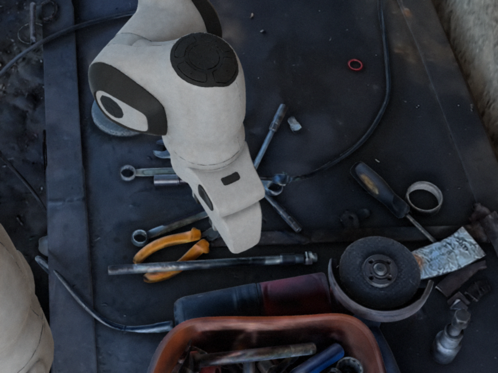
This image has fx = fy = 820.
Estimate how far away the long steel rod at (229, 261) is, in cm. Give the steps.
Real size: about 27.9 cm
Edge pixels: (108, 268), (317, 257)
Apparent size = sqrt((317 - 108)^2 + (268 - 257)^2) = 209 px
Depth = focal length * real size / apparent size = 820 * 27.9 / 209 = 109.5 cm
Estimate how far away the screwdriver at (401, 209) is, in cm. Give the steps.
Real size: about 15.9 cm
Edge pixels: (353, 165), (436, 240)
Apparent size = sqrt((436 - 353)^2 + (240 - 165)^2) = 112 px
Depth = focal length * real size / apparent size = 820 * 15.9 / 112 = 116.4 cm
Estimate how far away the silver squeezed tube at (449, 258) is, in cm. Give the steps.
Real size: about 4.5 cm
Edge pixels: (440, 240), (455, 270)
Apparent size = sqrt((455 - 440)^2 + (270 - 240)^2) = 34 px
Depth = focal length * real size / apparent size = 820 * 4.5 / 34 = 108.5 cm
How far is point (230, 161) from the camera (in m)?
0.926
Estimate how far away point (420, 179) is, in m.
1.197
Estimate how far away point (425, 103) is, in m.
1.279
